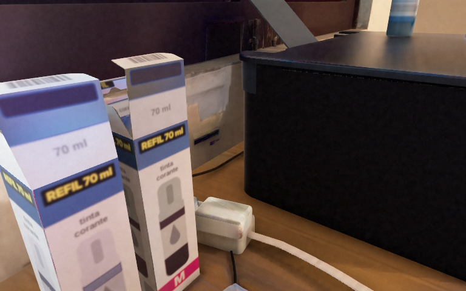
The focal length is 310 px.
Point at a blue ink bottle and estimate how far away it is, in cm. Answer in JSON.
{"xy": [401, 12], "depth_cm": 47.0}
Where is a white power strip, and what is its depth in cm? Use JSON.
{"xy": [215, 230], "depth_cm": 30.5}
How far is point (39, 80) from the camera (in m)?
0.146
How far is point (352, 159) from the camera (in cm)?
30.8
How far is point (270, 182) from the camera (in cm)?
38.1
